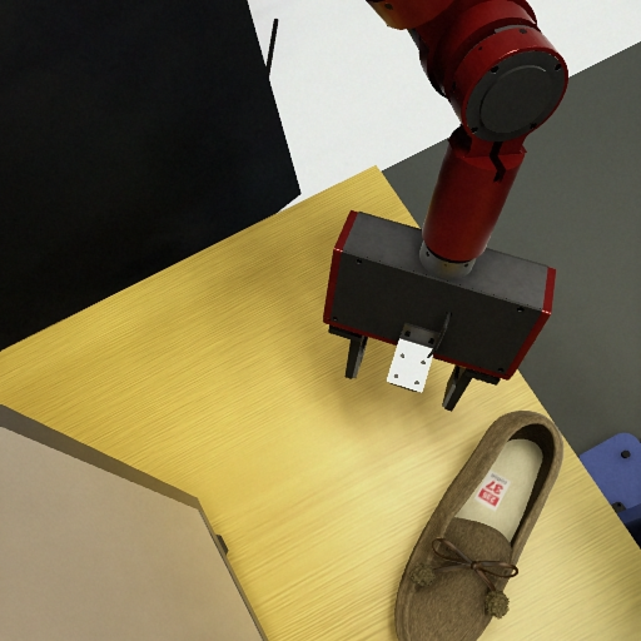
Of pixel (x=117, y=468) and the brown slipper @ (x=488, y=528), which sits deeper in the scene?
brown slipper @ (x=488, y=528)
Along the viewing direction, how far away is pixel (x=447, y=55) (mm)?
330
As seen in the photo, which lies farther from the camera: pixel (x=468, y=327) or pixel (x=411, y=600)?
pixel (x=411, y=600)
